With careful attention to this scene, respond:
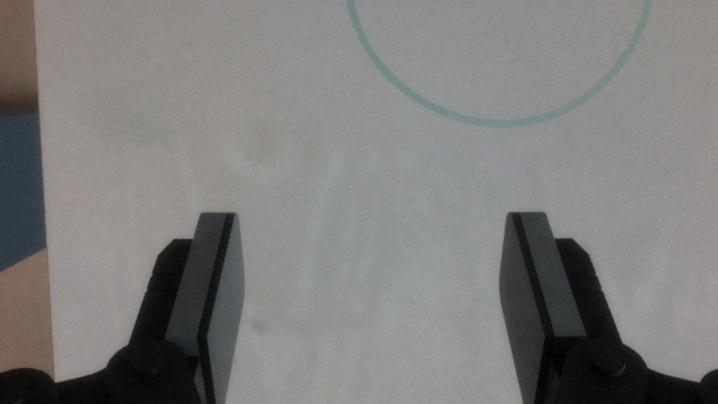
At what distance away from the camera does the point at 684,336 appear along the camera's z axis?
1.164 feet

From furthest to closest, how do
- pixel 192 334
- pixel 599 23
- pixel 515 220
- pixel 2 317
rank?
pixel 2 317 > pixel 599 23 > pixel 515 220 > pixel 192 334

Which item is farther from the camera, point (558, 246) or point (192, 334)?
point (558, 246)

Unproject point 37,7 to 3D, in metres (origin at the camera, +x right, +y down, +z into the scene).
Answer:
(-0.127, -0.077, 0.339)

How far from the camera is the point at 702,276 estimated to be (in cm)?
35.1

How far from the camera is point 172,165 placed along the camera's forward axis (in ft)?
1.141

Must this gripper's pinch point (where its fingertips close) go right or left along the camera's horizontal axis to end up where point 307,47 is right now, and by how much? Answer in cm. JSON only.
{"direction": "left", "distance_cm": 2.3}

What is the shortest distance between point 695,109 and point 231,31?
0.186m

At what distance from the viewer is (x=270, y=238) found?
352 millimetres

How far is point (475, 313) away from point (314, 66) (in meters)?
0.120

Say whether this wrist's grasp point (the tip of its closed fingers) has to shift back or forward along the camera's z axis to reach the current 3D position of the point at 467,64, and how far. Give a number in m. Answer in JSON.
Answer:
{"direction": "forward", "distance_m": 0.171}

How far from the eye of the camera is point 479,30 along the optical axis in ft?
1.108

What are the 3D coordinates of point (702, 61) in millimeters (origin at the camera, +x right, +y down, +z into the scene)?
(135, -55, 338)

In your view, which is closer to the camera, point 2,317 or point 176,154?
point 176,154

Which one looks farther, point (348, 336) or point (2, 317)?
point (2, 317)

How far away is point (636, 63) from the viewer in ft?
1.111

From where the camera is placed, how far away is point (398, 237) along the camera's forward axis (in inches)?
13.81

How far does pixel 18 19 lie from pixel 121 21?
2.679 feet

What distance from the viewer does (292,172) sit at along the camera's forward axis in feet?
1.140

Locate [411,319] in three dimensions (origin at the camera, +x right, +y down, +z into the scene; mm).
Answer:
(22, 48, 356)

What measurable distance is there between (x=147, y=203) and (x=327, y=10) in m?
0.106

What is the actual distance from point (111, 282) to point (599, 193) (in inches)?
7.98

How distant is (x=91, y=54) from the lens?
1.121ft

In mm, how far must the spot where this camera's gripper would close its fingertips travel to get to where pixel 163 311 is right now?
43

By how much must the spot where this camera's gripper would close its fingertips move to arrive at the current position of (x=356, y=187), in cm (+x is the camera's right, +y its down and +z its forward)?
(-0.4, -1.7, 17.9)

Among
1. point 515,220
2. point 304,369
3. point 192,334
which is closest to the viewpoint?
point 192,334

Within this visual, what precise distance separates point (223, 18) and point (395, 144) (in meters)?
0.084
